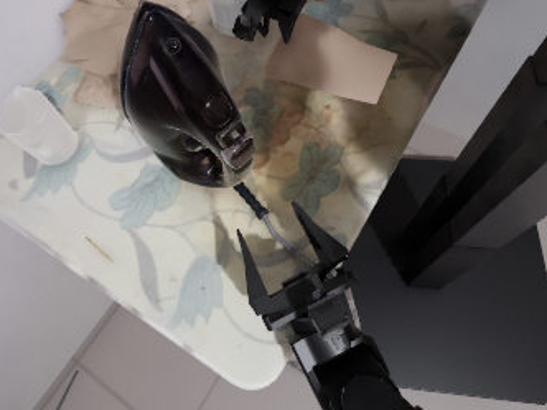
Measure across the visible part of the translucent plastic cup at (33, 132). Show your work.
Actual size ≈ 7.2 cm
Edge pixels: (22, 148), (53, 107)
Size in the image = sqrt((53 - 22)^2 + (148 - 107)^2) = 51 px
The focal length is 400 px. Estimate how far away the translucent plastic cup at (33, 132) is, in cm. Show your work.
Distance = focal length * actual size / size in the image = 400 * 7.2 / 51 = 56.5 cm
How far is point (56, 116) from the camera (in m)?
0.578
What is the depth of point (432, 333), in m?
0.968
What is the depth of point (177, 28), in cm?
35.6
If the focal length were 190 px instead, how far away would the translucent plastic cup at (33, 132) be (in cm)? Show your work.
Distance = focal length * actual size / size in the image = 190 * 7.2 / 51 = 26.8 cm
